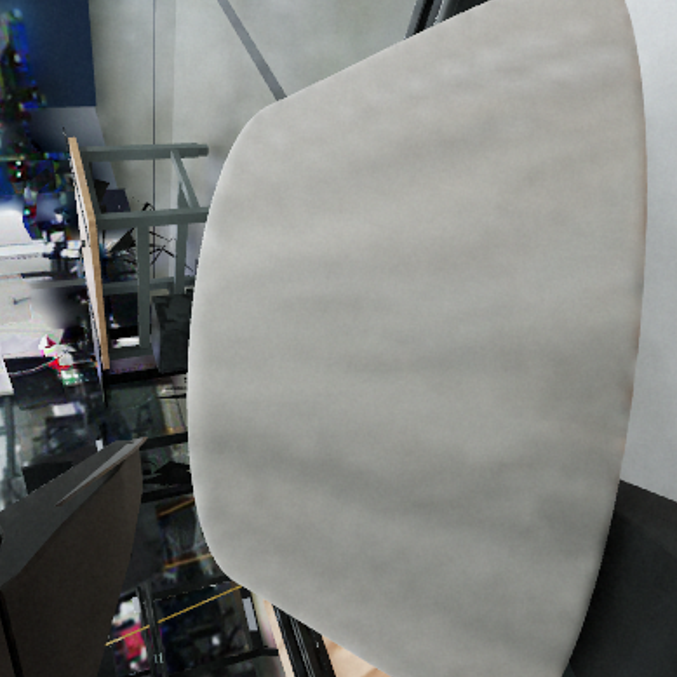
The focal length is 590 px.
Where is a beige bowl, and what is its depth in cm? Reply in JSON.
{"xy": [357, 270], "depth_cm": 8.9}
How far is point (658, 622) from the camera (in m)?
0.069
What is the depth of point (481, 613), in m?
0.088
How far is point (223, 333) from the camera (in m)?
0.103
